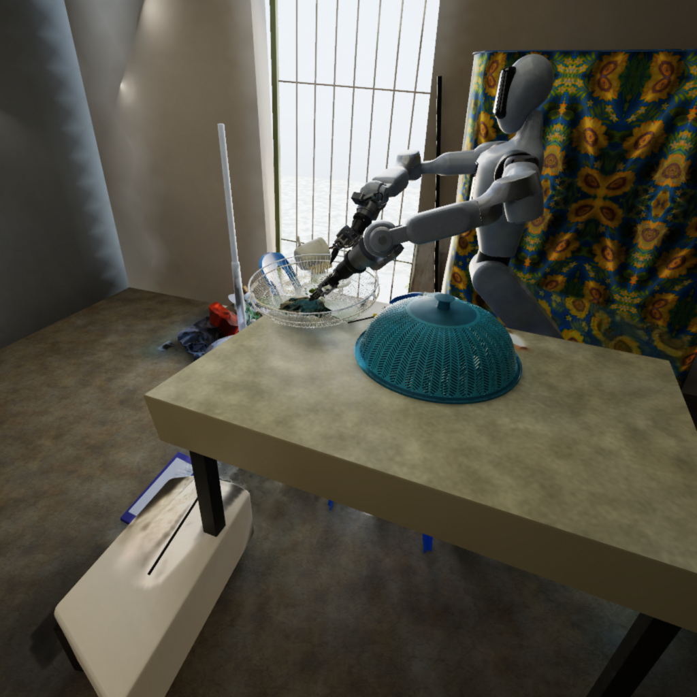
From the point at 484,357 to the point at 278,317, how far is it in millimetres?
668

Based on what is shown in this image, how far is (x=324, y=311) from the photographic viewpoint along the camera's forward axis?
1.404 meters

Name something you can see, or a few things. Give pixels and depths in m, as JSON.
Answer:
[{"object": "teal plastic food cover", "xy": [425, 356], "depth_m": 1.142}]

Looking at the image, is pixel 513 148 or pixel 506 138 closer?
pixel 513 148

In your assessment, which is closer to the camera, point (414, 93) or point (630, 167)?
point (630, 167)

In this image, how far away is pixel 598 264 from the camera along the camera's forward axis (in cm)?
195.1

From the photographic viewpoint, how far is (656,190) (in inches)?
69.21

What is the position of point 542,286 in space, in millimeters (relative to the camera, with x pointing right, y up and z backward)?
(885, 281, -2101)

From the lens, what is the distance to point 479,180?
5.120ft

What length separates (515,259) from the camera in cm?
210.1

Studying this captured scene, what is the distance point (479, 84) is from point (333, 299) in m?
1.195

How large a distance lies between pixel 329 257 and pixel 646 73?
4.316 ft

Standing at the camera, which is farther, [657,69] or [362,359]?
[657,69]

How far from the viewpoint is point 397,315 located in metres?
1.249

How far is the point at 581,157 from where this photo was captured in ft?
5.975

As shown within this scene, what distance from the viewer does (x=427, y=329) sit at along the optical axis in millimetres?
1177

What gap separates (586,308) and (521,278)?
12.19 inches

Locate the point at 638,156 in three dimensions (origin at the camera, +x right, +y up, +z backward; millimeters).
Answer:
(1092, 723, -1730)
